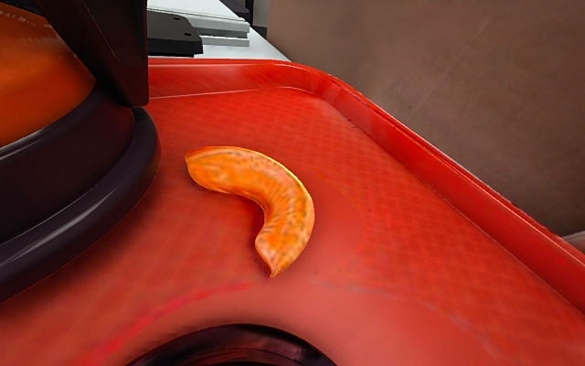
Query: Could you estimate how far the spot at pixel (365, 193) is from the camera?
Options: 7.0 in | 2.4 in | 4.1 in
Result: 4.1 in
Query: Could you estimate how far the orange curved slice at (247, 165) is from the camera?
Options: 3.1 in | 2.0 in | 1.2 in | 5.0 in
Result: 3.1 in
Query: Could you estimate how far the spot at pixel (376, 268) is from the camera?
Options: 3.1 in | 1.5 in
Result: 3.1 in
